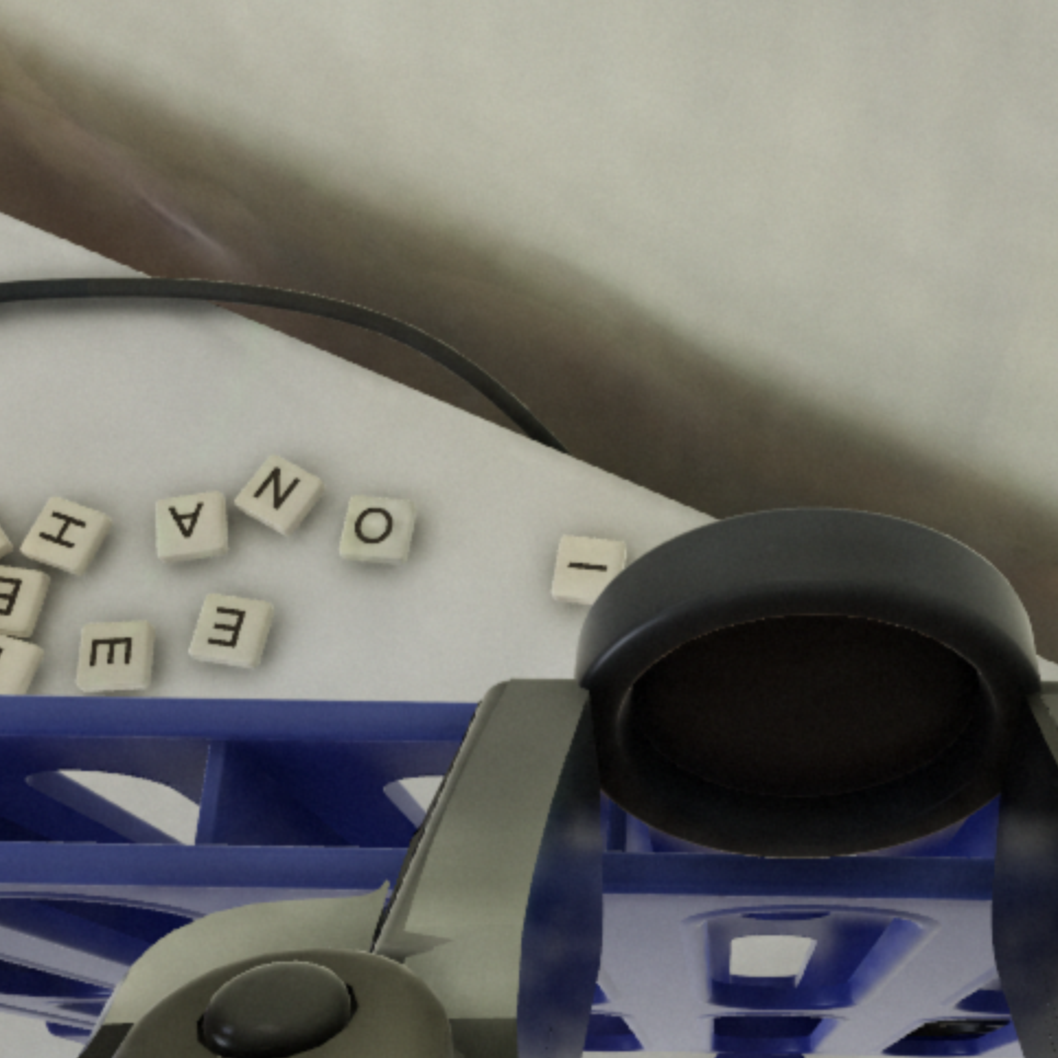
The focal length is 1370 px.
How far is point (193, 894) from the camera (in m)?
0.119
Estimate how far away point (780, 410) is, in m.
0.450
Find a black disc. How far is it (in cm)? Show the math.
Location: (772, 671)
Edge pixels: (591, 718), (1033, 645)
Span in pixels = √((1033 − 591)² + (718 − 645)²) = 448 px
Physical span ≈ 2.9 cm
Distance = focal length × physical span ÷ span in pixels = 1370 × 2.9 ÷ 448 = 8.9 cm
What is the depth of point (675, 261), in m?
0.404
